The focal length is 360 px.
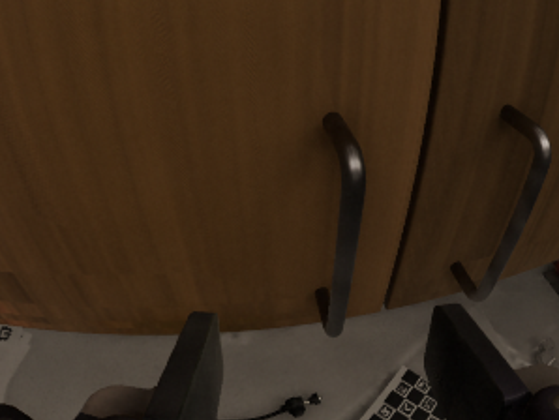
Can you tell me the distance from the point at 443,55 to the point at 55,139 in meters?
0.15

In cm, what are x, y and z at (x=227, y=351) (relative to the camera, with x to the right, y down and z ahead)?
(-10.9, 30.3, 71.9)

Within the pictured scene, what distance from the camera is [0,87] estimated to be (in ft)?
0.34

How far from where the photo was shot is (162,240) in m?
0.16

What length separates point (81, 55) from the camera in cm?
10.2

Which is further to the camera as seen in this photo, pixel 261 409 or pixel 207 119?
pixel 261 409

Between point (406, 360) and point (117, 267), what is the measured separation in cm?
68.0

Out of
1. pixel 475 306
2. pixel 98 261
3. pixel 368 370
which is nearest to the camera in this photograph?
pixel 98 261

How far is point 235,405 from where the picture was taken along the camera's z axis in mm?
623

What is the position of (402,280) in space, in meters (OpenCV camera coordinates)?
(0.071, 0.043, 0.200)

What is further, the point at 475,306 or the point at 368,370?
the point at 475,306

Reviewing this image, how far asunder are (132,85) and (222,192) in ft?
0.18

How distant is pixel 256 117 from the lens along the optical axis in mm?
125

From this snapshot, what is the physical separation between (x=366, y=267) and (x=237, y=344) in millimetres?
621

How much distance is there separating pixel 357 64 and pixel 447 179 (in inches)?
2.95

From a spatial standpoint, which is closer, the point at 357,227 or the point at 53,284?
the point at 357,227

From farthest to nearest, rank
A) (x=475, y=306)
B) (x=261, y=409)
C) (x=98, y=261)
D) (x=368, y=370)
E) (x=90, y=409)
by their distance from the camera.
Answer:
(x=475, y=306), (x=368, y=370), (x=261, y=409), (x=98, y=261), (x=90, y=409)

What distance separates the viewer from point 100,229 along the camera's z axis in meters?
0.15

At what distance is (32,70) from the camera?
10.1cm

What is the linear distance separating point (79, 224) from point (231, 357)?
638mm

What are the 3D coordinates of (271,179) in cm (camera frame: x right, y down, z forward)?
(-0.3, -1.2, 14.3)

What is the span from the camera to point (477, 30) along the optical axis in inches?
4.37

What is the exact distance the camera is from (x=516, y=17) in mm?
108
